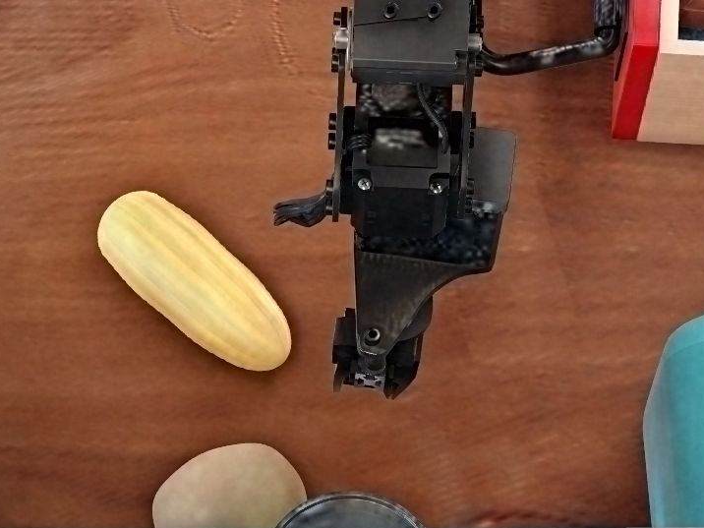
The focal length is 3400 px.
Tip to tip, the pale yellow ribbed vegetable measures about 0.1 m.
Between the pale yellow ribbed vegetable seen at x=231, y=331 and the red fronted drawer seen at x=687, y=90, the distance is 0.2 m.
